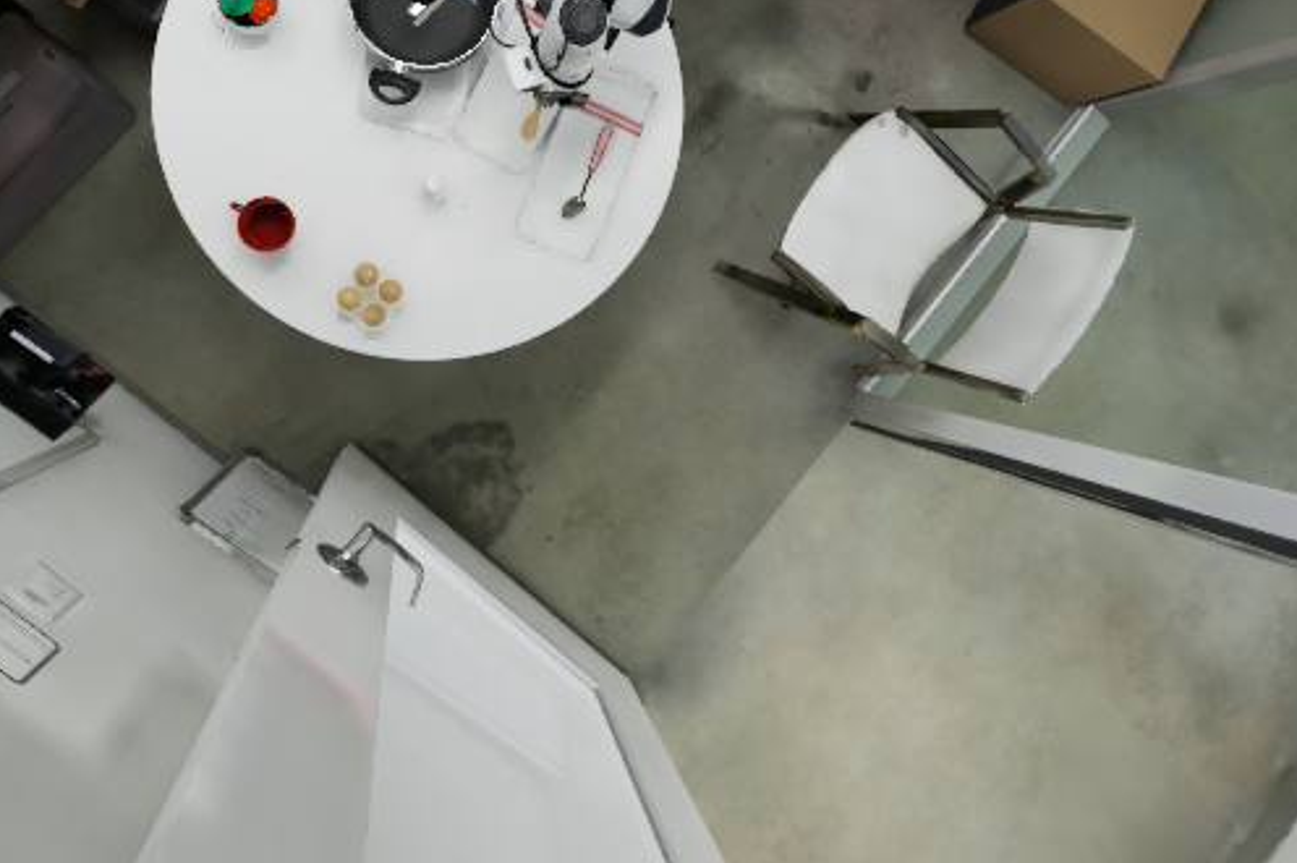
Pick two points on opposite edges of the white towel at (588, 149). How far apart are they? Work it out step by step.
Real size ≈ 33.7 cm
Opposite edges: (549, 248), (619, 73)
Size in the image = √((619 - 549)² + (248 - 73)²) = 188 px
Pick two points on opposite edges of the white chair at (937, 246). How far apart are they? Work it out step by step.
Real size ≈ 63.6 cm
Opposite edges: (825, 167), (1074, 342)
Size in the image = √((1074 - 825)² + (342 - 167)²) = 304 px
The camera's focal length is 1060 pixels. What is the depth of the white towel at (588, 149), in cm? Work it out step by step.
Depth = focal length × real size / size in the image = 1060 × 33.7 / 188 = 190.0 cm
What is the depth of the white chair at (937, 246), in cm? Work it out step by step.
Depth = focal length × real size / size in the image = 1060 × 63.6 / 304 = 221.8 cm
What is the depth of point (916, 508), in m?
2.783
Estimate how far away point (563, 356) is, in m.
2.598
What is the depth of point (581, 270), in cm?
190.1
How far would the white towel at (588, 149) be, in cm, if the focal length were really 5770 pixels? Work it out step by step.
Depth = focal length × real size / size in the image = 5770 × 33.7 / 188 = 1034.3 cm
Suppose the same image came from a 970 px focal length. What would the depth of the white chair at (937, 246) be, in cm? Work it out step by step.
Depth = focal length × real size / size in the image = 970 × 63.6 / 304 = 202.9 cm
